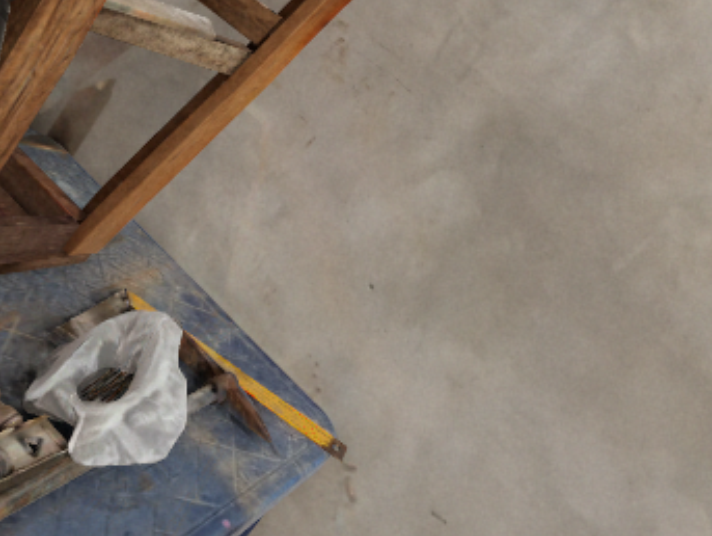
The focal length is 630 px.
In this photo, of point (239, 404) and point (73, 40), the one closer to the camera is point (73, 40).
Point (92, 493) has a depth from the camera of 0.689 metres.
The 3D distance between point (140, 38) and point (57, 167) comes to 0.513 metres.
